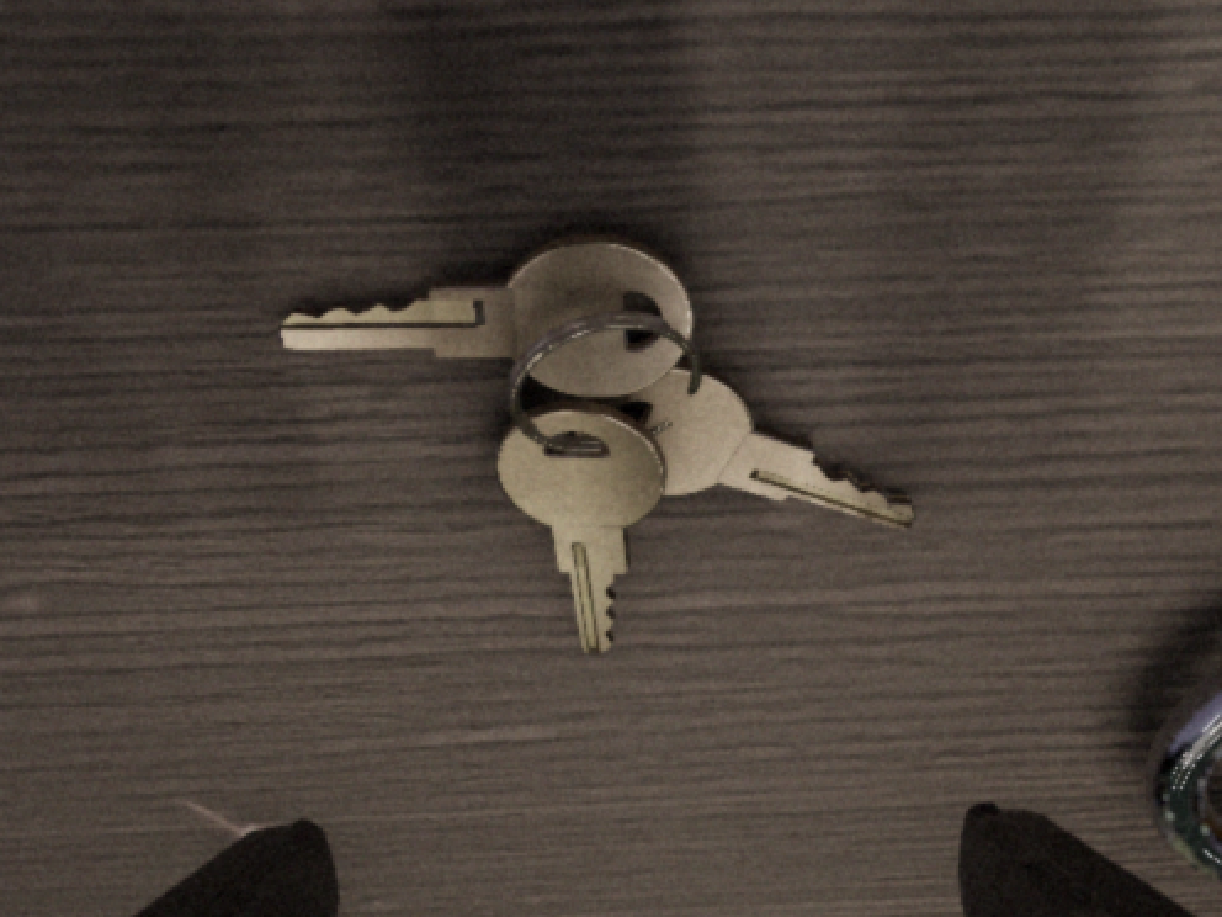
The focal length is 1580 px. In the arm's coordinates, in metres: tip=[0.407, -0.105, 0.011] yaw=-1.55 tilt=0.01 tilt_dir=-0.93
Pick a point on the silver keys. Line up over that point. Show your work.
Silver keys: pixel (540, 476)
Spot straight below the gripper: (634, 501)
Gap right in the image ≈ -0.010 m
Gap up in the image ≈ 0.004 m
Image right, in the arm's axes = (cos(yaw), sin(yaw)) = (cos(-1.55), sin(-1.55)) = (0.021, -1.000)
Image up, in the arm's axes = (-sin(yaw), cos(yaw)) = (1.000, 0.021)
Move = gap right · image right + gap up · image up = -0.010 · (0.021, -1.000) + 0.004 · (1.000, 0.021) = (0.004, 0.010) m
Goal = tip + move = (0.407, -0.105) + (0.004, 0.010) = (0.411, -0.095) m
Distance to move = √(0.004² + 0.010²) = 0.011 m
Already lined up (within 0.02 m)? 0.011 < 0.02, so yes
